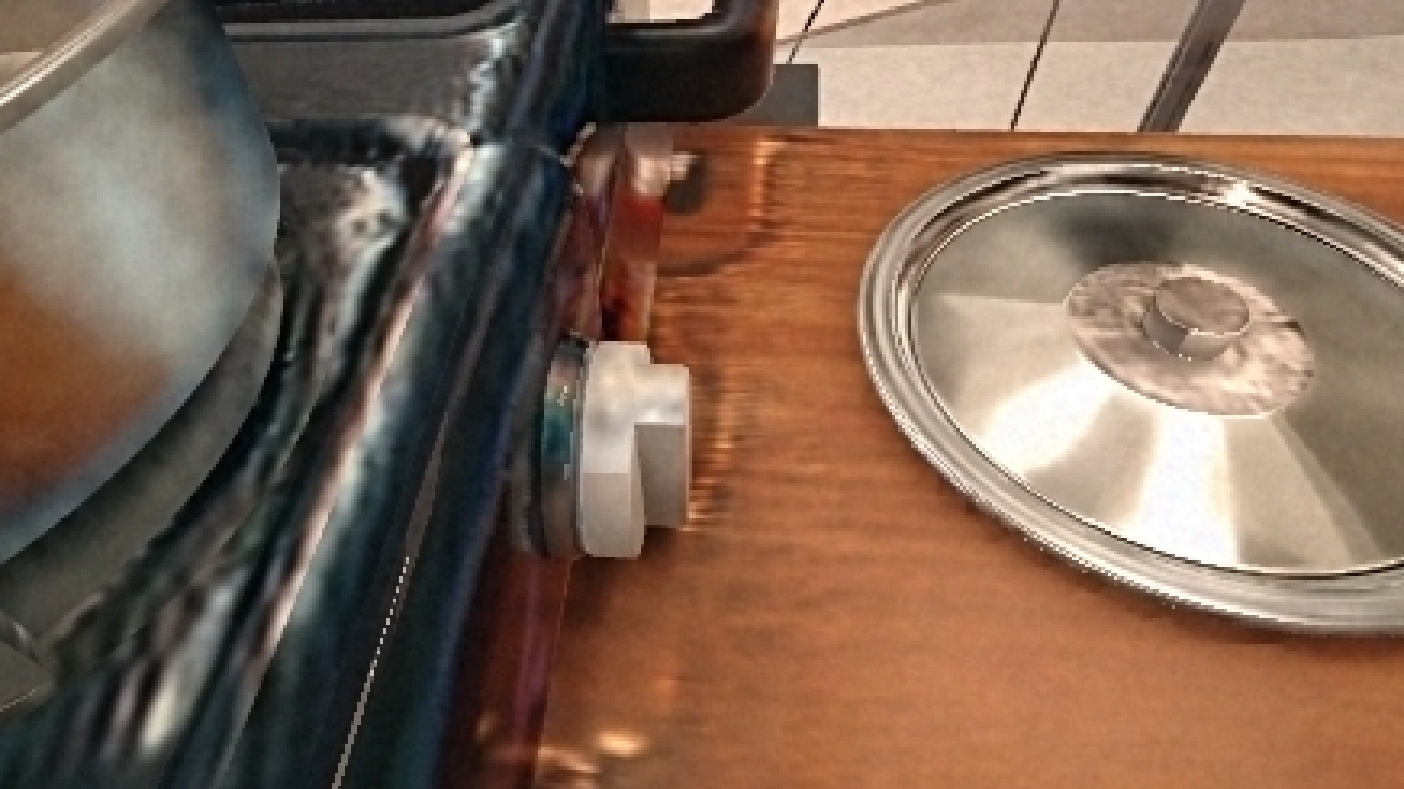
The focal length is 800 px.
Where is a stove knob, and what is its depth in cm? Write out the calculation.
Position in the image: (632, 394)
Endpoints: (634, 345), (634, 560)
Size in the image = 560 − 345 = 215 px
Actual size ≈ 2.6 cm
Distance = focal length × actual size / size in the image = 800 × 2.6 / 215 = 9.7 cm
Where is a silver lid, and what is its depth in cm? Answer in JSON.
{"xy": [1334, 468], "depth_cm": 11.0}
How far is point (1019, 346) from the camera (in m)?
0.13
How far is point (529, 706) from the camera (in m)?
0.09
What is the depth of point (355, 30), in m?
0.13
